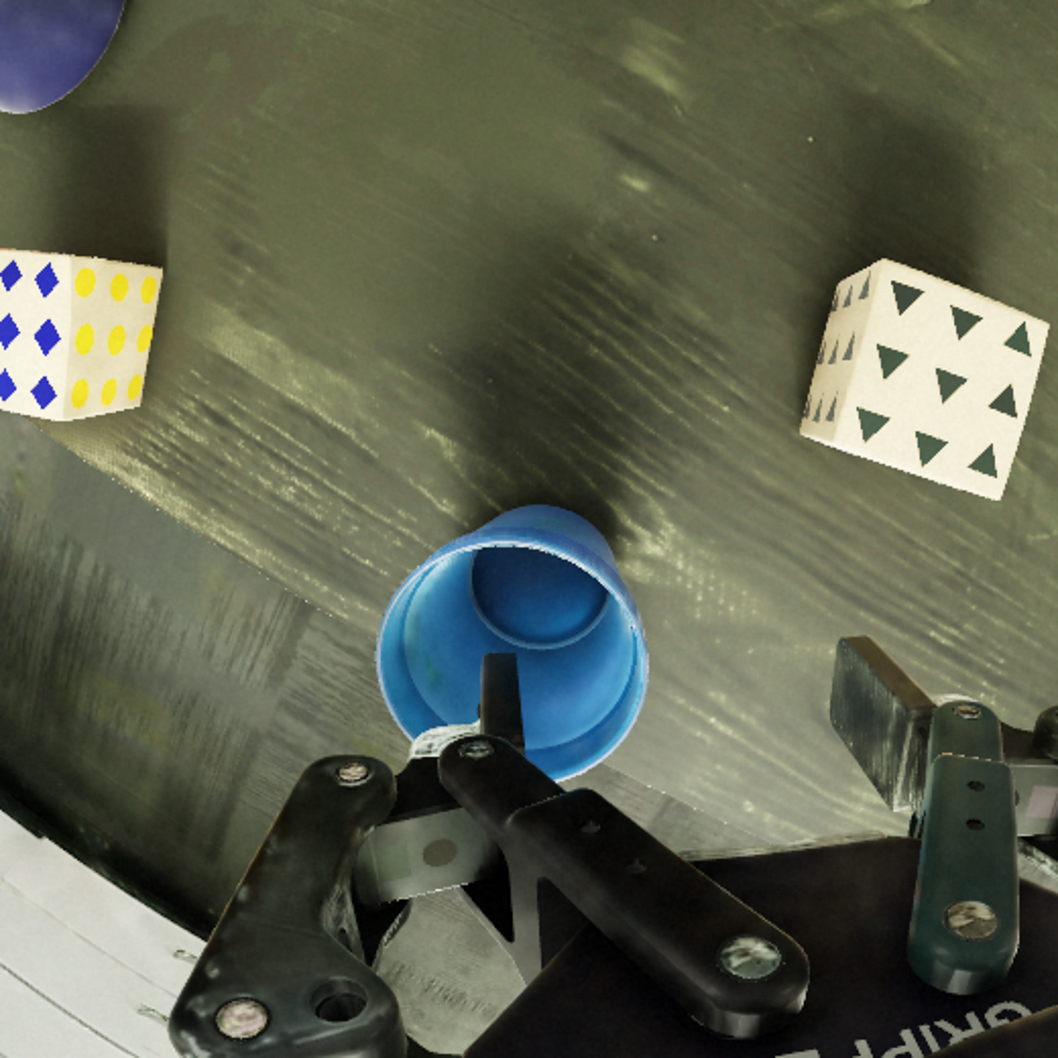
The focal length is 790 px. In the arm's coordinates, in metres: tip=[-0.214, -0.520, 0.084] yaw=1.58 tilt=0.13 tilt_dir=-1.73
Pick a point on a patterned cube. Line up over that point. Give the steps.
Patterned cube: at (35, 326)
Going straight down, the gripper lands at: (656, 535)
Error right in the picture ≈ -0.208 m
Error up in the picture ≈ 0.086 m
Picture right, in the arm's axes = (cos(yaw), sin(yaw)) = (cos(1.58), sin(1.58)) = (-0.009, 1.000)
Picture up, in the arm's axes = (-sin(yaw), cos(yaw)) = (-1.000, -0.009)
Move = error right × picture right + error up × picture up = -0.208 × (-0.009, 1.000) + 0.086 × (-1.000, -0.009) = (-0.084, -0.209) m
New position = tip + move = (-0.214, -0.520) + (-0.084, -0.209) = (-0.298, -0.729) m
Length of the move = √((-0.084)² + (-0.209)²) = 0.225 m
Lined up to begin with (within 0.02 m)? 0.225 ≥ 0.02, so no
